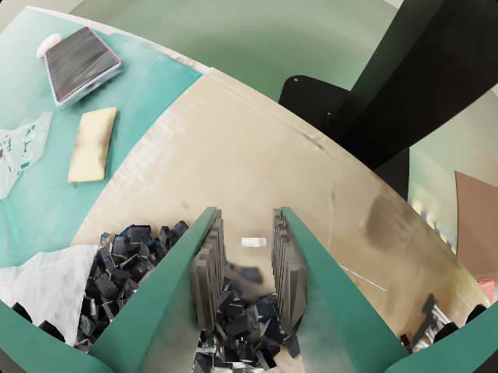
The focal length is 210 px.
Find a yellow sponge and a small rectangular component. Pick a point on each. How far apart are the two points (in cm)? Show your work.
Yellow sponge: at (85, 167), depth ≈ 13.1 cm
Small rectangular component: at (244, 241), depth ≈ 11.1 cm
Difference across the image ≈ 13.2 cm
Depth difference = 13.1 − 11.1 = 2.0 cm
Total distance = √(difference across the image² + depth difference²) = √(13.2² + 2.0²) = 13.4 cm
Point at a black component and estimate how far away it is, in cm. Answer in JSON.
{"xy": [103, 285], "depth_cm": 8.9}
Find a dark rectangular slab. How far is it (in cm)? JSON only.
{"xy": [96, 64], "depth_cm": 14.5}
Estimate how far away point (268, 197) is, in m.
0.125
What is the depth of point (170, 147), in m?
0.133
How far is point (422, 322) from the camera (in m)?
0.101
